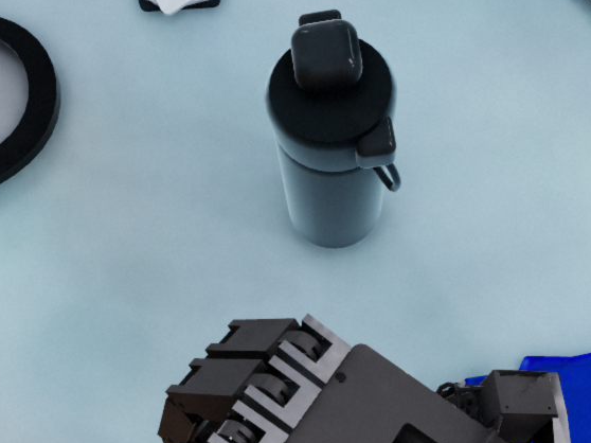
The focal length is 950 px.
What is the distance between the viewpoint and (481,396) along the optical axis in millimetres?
478

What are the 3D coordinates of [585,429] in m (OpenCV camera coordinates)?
(0.195, 0.140, 0.639)

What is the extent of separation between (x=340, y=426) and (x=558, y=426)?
107 mm

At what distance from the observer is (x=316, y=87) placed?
0.52m

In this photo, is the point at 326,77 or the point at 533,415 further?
the point at 326,77

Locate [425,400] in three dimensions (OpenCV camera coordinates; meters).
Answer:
(0.063, 0.087, 0.465)

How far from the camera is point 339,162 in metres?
0.55

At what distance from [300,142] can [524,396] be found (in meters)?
0.18

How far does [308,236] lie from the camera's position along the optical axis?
0.69m

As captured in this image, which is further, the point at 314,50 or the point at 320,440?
the point at 314,50

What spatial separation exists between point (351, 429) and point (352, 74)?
190 mm

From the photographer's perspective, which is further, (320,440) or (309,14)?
(309,14)

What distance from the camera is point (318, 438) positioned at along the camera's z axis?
44.2cm

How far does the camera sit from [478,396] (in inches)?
18.94

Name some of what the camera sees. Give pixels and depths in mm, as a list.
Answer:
- black bottle (337,217): 635 mm

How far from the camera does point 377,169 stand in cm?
57.4

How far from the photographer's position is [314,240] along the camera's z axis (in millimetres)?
690
